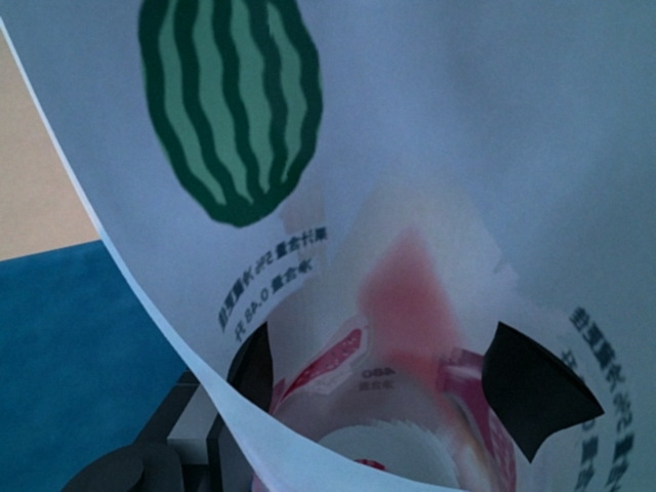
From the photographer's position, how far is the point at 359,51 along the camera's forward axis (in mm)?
58

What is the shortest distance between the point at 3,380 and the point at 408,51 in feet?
0.70

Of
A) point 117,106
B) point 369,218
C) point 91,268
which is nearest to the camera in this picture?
point 117,106

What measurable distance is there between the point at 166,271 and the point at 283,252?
3.7 centimetres

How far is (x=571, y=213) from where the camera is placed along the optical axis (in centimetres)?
5.5

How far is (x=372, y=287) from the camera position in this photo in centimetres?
8.9

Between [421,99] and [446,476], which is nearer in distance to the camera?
[421,99]

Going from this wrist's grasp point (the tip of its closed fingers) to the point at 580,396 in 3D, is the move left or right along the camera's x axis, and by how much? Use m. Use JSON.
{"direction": "right", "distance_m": 0.027}

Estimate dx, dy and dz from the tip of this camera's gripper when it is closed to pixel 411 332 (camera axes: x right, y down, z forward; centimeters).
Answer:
(1.3, -0.1, 2.2)

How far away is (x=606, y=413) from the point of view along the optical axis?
0.04 meters

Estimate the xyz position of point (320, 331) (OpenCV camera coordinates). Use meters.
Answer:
(-0.002, 0.026, 0.095)

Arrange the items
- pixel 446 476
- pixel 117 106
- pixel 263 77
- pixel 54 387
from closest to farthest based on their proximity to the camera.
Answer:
pixel 117 106 < pixel 263 77 < pixel 446 476 < pixel 54 387

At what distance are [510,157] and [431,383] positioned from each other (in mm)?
82

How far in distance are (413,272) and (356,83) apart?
4.8 cm

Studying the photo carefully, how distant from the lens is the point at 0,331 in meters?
0.16

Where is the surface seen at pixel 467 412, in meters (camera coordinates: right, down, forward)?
(0.044, 0.052, 0.099)

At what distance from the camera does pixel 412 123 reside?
0.07 metres

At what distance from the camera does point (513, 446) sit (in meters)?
0.07

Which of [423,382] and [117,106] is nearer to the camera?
[117,106]

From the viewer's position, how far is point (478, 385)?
3.40 inches

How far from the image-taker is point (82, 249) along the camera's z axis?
0.597 feet

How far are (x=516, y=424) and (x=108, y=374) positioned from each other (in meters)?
0.17

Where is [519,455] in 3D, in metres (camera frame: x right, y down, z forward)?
(0.041, 0.045, 0.069)

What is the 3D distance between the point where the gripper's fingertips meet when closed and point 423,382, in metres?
0.05

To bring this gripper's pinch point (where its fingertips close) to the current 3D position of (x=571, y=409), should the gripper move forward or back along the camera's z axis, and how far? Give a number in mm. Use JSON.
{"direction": "back", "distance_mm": 25}

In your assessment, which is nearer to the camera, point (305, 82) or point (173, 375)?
point (305, 82)
